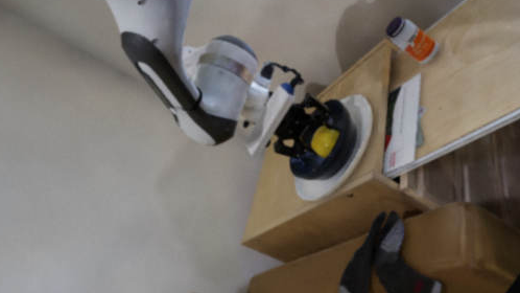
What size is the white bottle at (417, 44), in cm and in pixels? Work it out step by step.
Actual size ≈ 9.6 cm
Edge pixels: (397, 28), (433, 57)
Size in the image = sqrt((433 - 397)^2 + (57 - 28)^2) = 46 px
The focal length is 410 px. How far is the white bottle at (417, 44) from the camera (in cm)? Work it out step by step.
Distance = focal length * actual size / size in the image = 410 * 9.6 / 46 = 85.6 cm
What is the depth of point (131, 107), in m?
1.359
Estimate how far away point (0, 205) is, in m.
1.057
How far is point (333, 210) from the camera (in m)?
0.887
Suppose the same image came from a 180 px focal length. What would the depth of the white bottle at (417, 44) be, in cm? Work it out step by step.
Distance = focal length * actual size / size in the image = 180 * 9.6 / 46 = 37.6 cm
